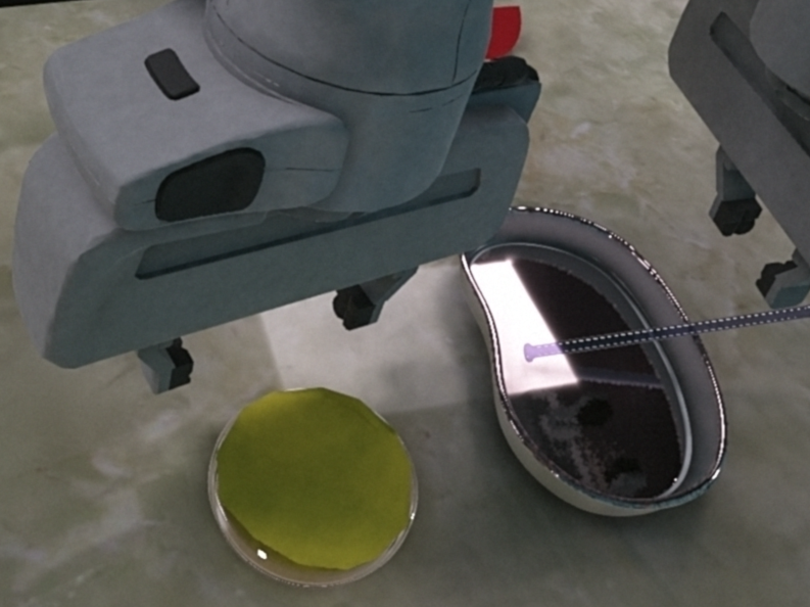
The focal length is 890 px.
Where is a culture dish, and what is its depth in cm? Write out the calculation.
Pixel: (294, 520)
Opposite edges: (213, 453), (412, 519)
Size in pixels = √((412 − 213)² + (519 − 453)²) = 210 px
True size ≈ 8.6 cm
Depth = focal length × true size ÷ size in pixels = 890 × 8.6 ÷ 210 = 36.4 cm
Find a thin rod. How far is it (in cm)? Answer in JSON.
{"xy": [790, 314], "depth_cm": 48.6}
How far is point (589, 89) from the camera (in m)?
0.688
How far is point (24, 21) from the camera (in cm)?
57.4
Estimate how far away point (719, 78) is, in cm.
42.0
